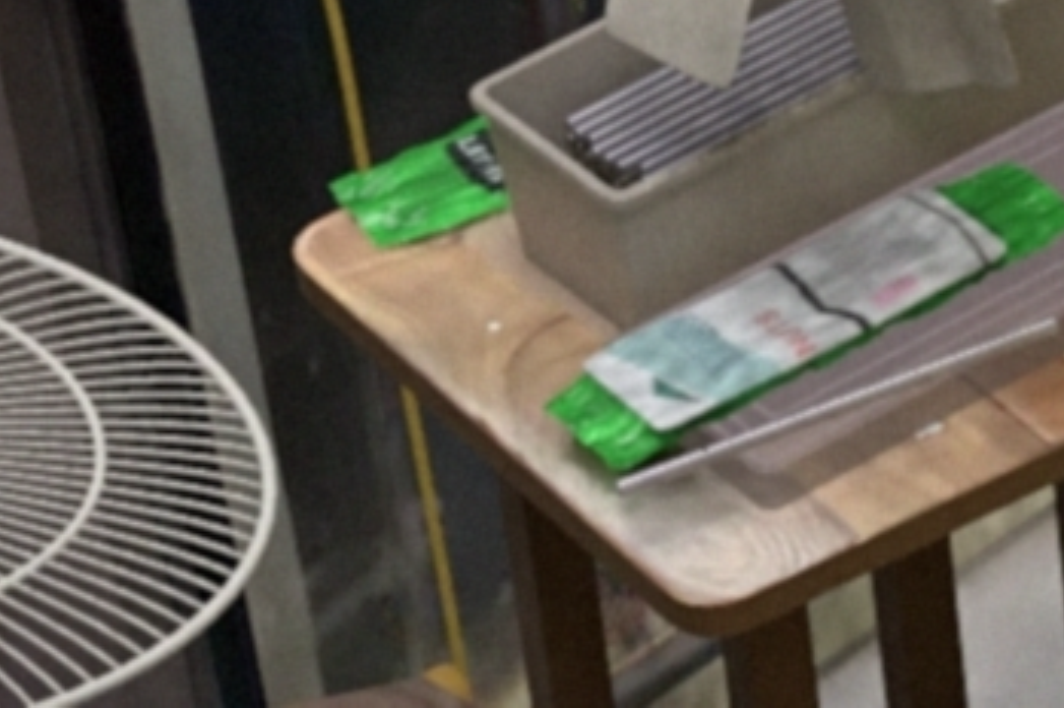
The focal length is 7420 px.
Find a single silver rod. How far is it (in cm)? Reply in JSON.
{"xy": [794, 419], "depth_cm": 309.0}
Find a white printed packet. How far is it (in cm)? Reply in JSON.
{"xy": [736, 349], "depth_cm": 312.7}
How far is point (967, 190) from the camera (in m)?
3.206
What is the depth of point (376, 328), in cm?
322.3
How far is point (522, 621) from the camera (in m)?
3.375
